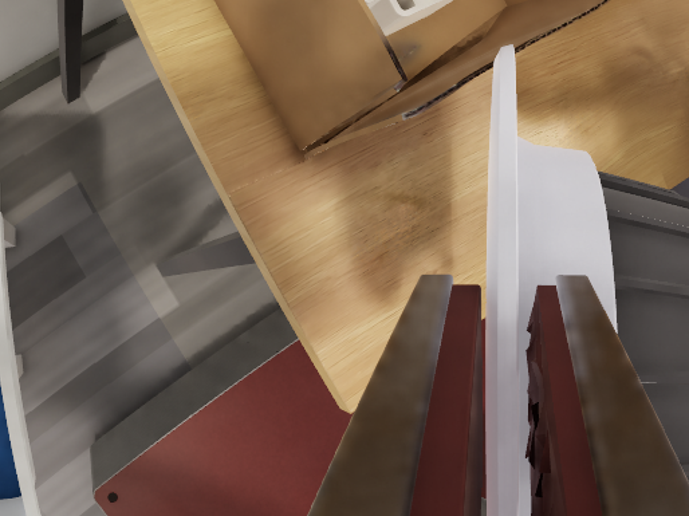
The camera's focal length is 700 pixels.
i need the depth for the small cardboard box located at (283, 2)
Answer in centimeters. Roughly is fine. approx. 29 cm
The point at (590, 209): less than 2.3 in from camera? no
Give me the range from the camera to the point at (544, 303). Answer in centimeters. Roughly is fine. approx. 6 cm
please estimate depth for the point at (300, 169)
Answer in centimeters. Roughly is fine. approx. 36 cm
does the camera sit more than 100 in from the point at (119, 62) no
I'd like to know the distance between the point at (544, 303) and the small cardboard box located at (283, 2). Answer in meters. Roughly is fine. approx. 0.26 m
